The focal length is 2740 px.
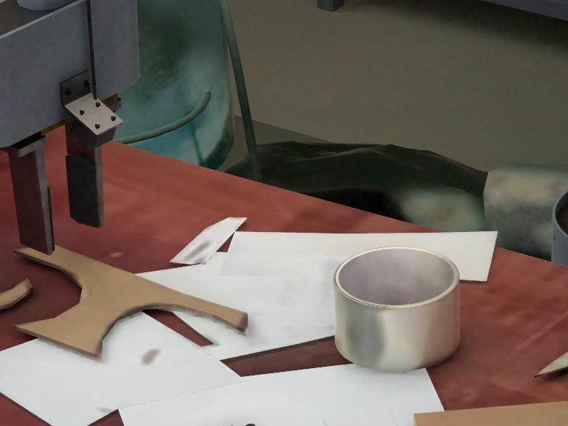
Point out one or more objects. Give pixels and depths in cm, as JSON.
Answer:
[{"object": "tape roll", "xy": [410, 310], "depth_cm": 184.1}, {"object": "curved cardboard offcut", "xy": [98, 315], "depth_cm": 193.4}, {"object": "long cut paper", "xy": [248, 255], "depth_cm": 201.3}, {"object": "paper strip", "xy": [192, 255], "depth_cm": 201.4}]

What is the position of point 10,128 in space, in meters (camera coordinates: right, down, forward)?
(-0.188, -0.058, 1.890)

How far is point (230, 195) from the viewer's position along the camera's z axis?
2.105m

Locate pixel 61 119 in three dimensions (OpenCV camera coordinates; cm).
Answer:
(-15.7, -6.6, 192.8)

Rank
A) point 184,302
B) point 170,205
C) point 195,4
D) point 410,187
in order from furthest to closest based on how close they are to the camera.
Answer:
point 410,187
point 195,4
point 170,205
point 184,302

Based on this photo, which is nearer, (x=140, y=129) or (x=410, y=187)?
(x=140, y=129)

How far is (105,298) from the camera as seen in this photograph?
76.97 inches

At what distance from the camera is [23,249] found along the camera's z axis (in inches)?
79.71

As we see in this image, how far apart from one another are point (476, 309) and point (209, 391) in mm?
213

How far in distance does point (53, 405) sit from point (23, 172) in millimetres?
195

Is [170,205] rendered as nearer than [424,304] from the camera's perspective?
No

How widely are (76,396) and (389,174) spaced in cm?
200.7

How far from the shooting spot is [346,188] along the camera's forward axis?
378.0 cm

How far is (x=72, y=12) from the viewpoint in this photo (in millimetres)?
1902

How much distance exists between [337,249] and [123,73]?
0.677 ft

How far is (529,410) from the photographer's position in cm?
178.3

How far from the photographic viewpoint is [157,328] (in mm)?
1923

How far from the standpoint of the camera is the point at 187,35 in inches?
125.13
